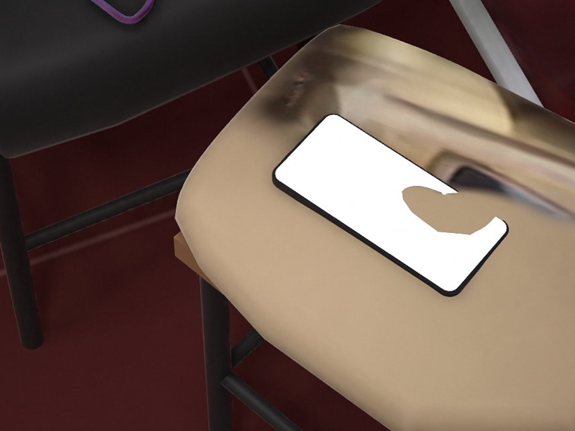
what is distance of point (x=262, y=234) to the camera
Round it.

146 cm.

Length of the straight line joining point (x=262, y=234) and the smartphone at (x=321, y=171)? Round it.

6 cm.

What's the depth to the purple hanger at (x=106, y=8)? Round it.

152 cm.

how far apart point (x=547, y=127) and point (x=400, y=159)
Round it.

12 cm.

How much distance separates the camera from the smartphone at (x=321, y=171)? Round it.

147 cm.

Please report the distance between the lens and point (x=400, y=159). Round it.

147 cm.

